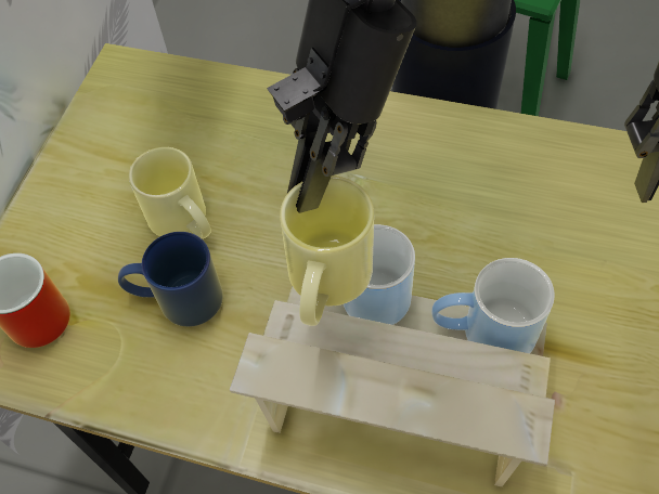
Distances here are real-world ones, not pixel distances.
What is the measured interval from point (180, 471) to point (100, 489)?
0.17 meters

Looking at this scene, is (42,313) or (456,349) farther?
(42,313)

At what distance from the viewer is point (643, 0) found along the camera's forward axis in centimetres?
228.0

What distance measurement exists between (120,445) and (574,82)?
1515 millimetres

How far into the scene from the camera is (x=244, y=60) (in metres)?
2.23

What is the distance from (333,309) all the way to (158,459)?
0.89 meters

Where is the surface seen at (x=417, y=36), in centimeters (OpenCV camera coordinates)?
(12.8, -30.7, 112.1)

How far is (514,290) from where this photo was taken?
33.46 inches

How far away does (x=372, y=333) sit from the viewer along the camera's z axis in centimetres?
80.7

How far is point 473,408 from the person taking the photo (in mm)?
699

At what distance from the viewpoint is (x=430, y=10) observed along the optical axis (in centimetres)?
106.6

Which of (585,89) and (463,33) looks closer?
(463,33)

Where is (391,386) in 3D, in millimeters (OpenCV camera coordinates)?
(58, 131, 715)

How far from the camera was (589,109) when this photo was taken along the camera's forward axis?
2.07m

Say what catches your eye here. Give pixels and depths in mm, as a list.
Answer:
- pale yellow mug (341, 236): 737 mm
- light blue mug (505, 288): 851 mm
- wooden tiered shelf (509, 406): 699 mm
- navy blue mug (172, 254): 931 mm

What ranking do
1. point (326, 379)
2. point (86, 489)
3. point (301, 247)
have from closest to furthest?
point (301, 247)
point (326, 379)
point (86, 489)

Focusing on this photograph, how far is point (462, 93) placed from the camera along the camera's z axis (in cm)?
117.3

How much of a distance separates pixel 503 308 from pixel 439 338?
0.367 ft
